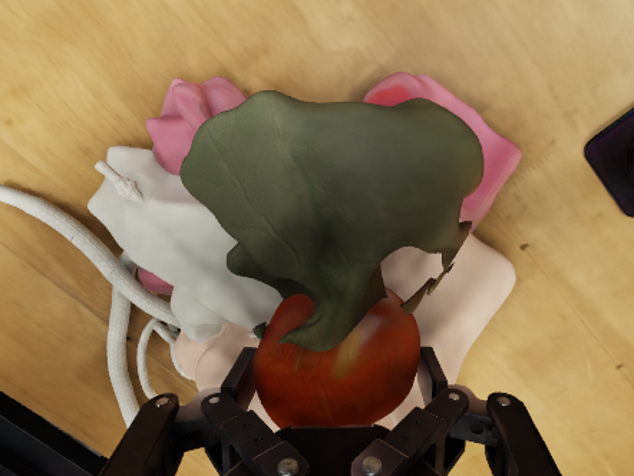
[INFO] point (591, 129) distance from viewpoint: 228mm
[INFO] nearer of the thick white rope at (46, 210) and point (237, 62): point (237, 62)
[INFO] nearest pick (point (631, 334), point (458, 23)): point (458, 23)
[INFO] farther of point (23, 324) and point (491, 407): point (23, 324)
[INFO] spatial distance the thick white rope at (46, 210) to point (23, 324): 127mm
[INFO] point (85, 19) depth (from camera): 239mm
